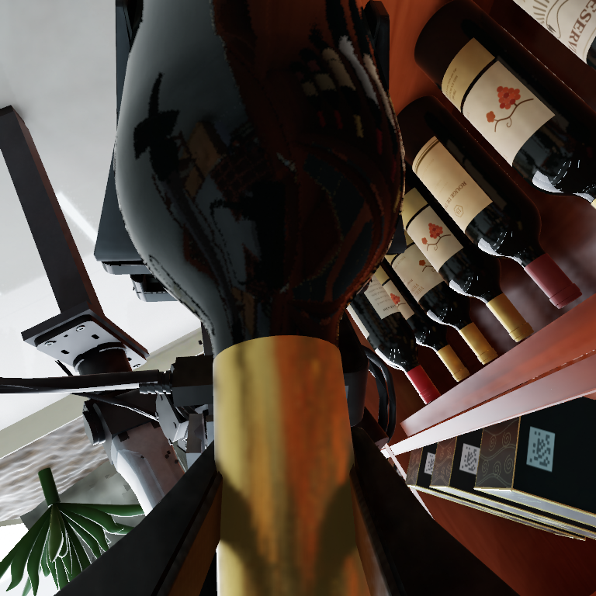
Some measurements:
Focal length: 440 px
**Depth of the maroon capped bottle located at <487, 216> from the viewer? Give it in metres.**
0.477 m, roughly.

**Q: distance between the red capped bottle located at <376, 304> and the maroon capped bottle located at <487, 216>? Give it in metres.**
The distance is about 0.254 m.

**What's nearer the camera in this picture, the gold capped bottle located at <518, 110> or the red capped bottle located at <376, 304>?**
I'd say the gold capped bottle.

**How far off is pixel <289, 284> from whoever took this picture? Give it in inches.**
Somewhere near 3.3 in.

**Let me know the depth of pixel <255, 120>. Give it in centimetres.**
That's 8.0 cm.

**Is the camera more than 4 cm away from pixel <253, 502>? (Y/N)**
Y

